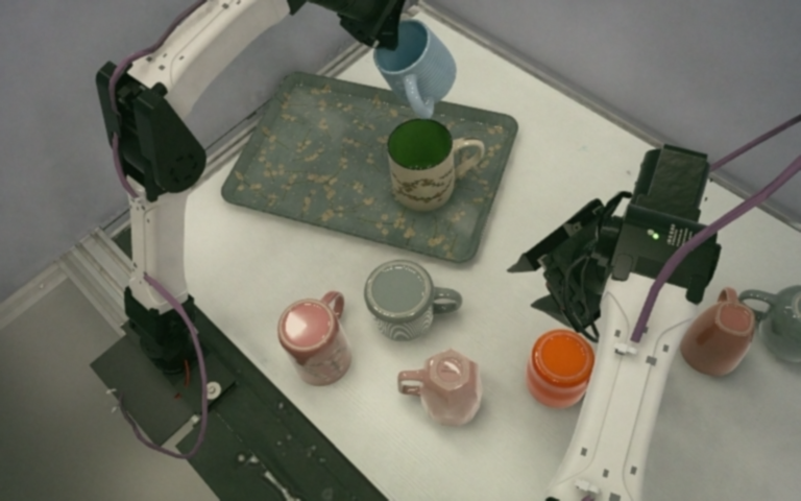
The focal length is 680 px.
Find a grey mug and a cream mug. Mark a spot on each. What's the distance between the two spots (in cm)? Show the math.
Grey mug: pixel (391, 308), depth: about 93.2 cm
Cream mug: pixel (415, 187), depth: about 104.0 cm
Offset in the image plane: about 18.0 cm
Depth offset = 104.0 - 93.2 = 10.8 cm
Distance = sqrt(offset in the image plane^2 + depth offset^2) = sqrt(18.0^2 + 10.8^2) = 21.0 cm
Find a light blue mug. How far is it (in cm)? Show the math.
Pixel: (408, 72)
Opposite edges: (393, 90), (442, 41)
Apparent size = sqrt((442 - 393)^2 + (90 - 41)^2) = 69 px
Real size: about 9.7 cm
Depth = focal length * real size / apparent size = 680 * 9.7 / 69 = 95.6 cm
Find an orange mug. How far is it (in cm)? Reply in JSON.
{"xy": [547, 370], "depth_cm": 86.5}
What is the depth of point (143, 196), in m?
0.762
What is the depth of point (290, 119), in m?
1.228
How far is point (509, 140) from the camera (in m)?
1.151
